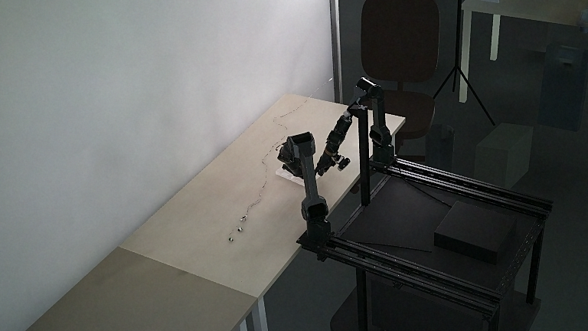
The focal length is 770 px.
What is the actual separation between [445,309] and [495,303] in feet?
1.078

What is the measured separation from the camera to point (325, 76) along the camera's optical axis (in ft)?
14.913

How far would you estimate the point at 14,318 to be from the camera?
2.801 meters

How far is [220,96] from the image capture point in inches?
142.80

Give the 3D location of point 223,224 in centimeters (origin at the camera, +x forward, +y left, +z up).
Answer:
(329.3, 30.1, -25.2)

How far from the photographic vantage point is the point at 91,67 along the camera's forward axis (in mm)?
2841

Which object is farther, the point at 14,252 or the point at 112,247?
the point at 112,247

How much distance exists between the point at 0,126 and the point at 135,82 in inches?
26.16

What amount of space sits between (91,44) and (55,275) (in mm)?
890

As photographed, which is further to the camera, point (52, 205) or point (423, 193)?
point (423, 193)

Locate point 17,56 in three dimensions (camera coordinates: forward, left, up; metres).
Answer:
(2.530, 0.913, 0.360)

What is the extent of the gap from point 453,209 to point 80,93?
1.546 meters

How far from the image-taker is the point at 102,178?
119.55 inches

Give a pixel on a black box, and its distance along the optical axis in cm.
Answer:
(475,235), 300.9 cm

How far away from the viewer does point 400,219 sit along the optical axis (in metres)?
3.236

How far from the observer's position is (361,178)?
3.253 meters

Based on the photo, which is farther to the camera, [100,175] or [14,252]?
[100,175]

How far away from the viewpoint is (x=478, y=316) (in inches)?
119.60
